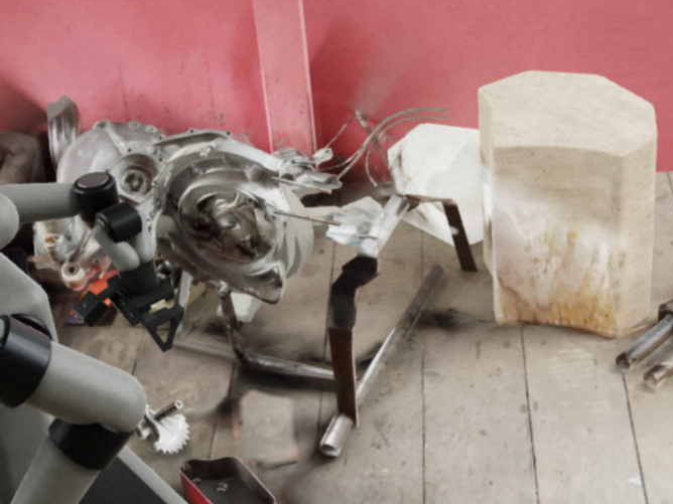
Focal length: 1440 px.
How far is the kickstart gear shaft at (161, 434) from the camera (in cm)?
241.1
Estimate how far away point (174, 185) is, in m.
2.323
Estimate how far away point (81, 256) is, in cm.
280.5
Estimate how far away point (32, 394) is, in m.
1.674
